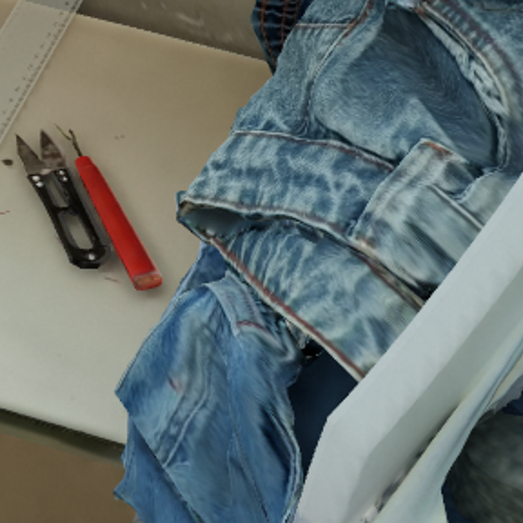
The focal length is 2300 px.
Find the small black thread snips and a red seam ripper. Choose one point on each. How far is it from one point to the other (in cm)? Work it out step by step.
Small black thread snips: at (48, 153), depth ≈ 121.8 cm
Red seam ripper: at (131, 251), depth ≈ 116.1 cm
Difference across the image ≈ 6.9 cm
Depth difference = 121.8 − 116.1 = 5.7 cm
Distance = √(difference across the image² + depth difference²) = √(6.9² + 5.7²) = 8.9 cm
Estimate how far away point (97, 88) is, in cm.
126.3
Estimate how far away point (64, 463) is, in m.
1.621
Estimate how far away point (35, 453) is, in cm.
162.3
